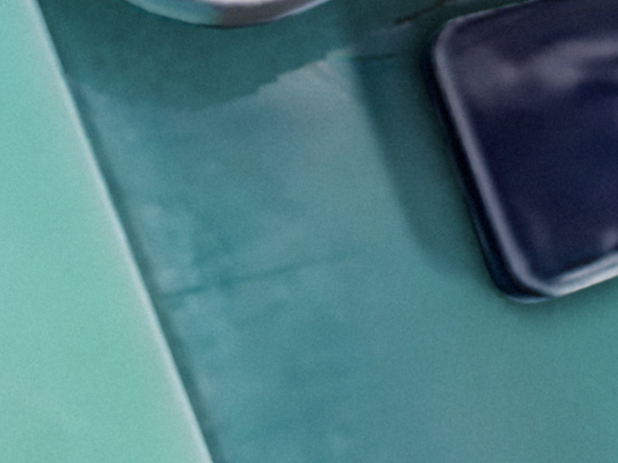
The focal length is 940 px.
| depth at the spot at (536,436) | 22 centimetres |
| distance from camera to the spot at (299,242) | 21 centimetres |
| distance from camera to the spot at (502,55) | 23 centimetres |
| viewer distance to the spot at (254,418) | 20 centimetres |
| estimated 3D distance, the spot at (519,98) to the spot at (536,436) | 8 centimetres |
